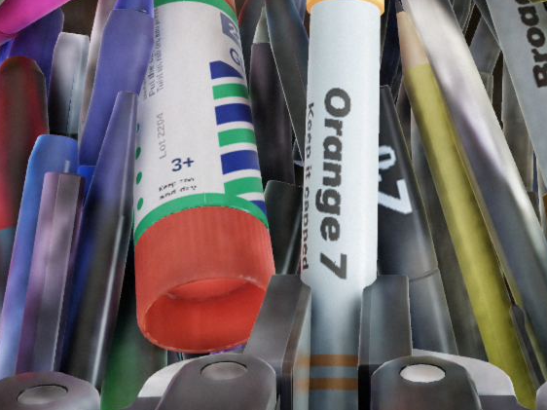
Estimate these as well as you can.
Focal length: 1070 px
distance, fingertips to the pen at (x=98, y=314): 6.0 cm
